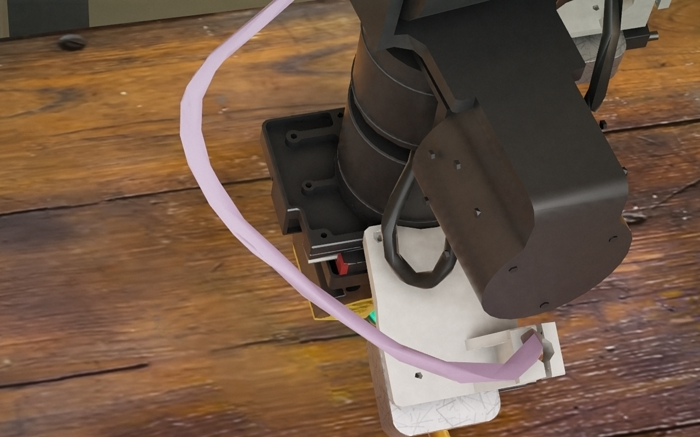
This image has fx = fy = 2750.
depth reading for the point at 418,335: 1007 mm
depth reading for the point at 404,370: 1004 mm
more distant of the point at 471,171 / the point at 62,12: the point at 62,12
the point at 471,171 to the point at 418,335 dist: 102 mm
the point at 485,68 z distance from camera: 920 mm
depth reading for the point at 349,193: 1029 mm
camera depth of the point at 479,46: 925 mm
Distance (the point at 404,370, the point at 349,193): 73 mm
